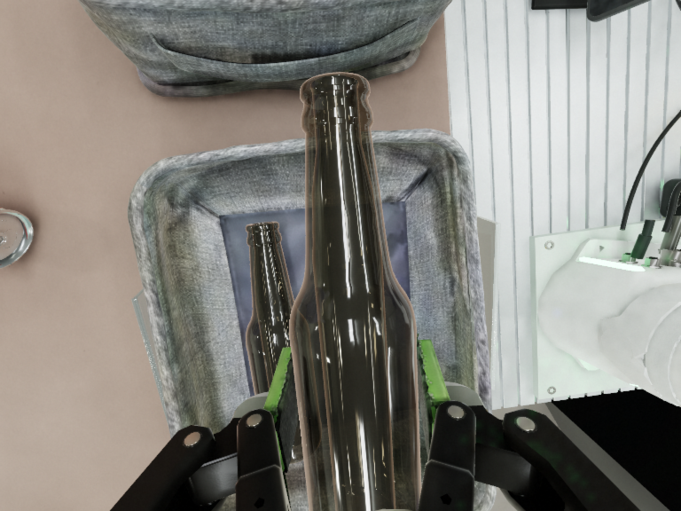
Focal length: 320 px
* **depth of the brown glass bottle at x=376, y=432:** 11.6 cm
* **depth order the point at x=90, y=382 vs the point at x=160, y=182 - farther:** the point at x=90, y=382
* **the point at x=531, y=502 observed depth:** 9.5 cm
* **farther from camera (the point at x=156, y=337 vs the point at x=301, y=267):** the point at x=301, y=267
